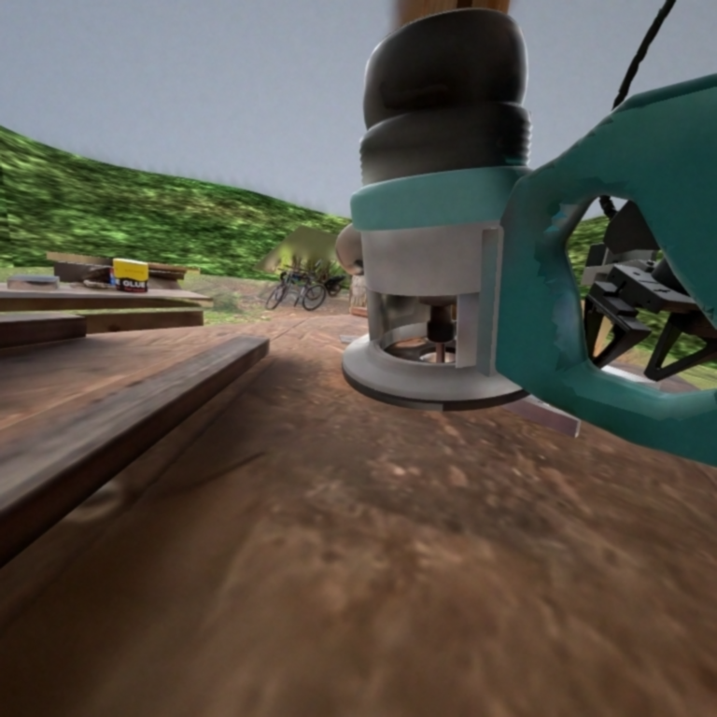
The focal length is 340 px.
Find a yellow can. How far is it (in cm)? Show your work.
Location: (138, 271)
Edges: (130, 259), (130, 292)
Apparent size = 292 - 259 = 33 px
Physical size ≈ 9.8 cm
Depth = focal length · physical size / apparent size = 340 · 9.8 / 33 = 101.0 cm
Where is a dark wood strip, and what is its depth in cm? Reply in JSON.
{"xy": [92, 430], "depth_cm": 11.5}
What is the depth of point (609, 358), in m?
0.31
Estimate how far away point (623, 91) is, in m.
0.30
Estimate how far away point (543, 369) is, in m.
0.18
